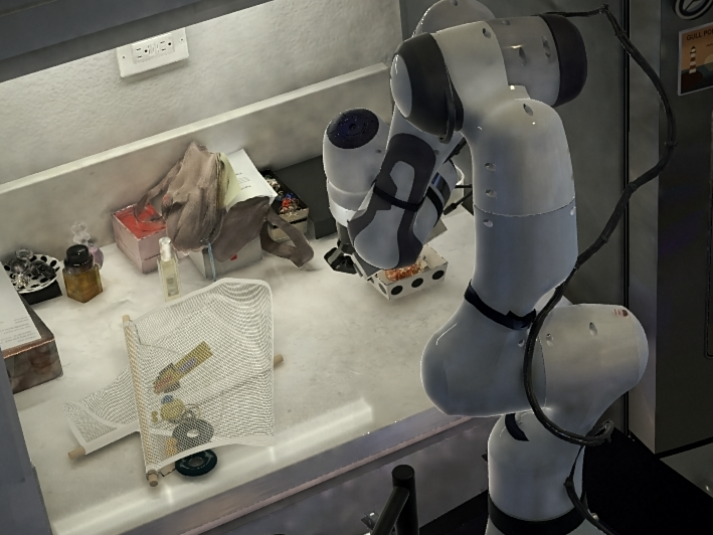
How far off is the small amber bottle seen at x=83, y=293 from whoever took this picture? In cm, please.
249 centimeters
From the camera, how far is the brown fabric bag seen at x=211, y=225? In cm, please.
246 centimeters
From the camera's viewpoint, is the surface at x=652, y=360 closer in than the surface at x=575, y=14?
no
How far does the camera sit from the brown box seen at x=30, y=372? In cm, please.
232 centimeters
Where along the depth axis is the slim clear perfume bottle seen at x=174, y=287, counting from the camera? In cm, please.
245 centimeters
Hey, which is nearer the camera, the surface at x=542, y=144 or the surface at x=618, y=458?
the surface at x=542, y=144
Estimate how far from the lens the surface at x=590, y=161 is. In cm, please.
225 centimeters
